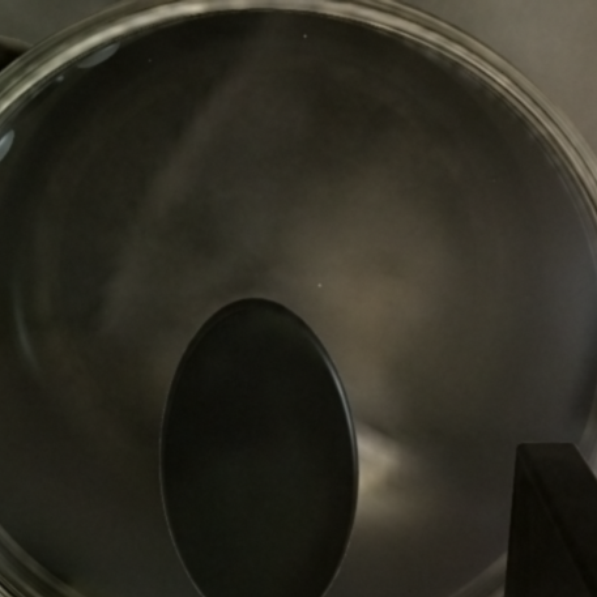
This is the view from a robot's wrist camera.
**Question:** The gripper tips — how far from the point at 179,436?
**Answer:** 0.051 m

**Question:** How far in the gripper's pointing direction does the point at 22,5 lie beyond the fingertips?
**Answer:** 0.178 m

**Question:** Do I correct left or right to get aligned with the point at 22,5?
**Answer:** left

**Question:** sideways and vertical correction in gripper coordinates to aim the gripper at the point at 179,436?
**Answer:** left: 0.014 m; down: 0.016 m

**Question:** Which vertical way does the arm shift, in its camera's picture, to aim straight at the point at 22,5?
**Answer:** up

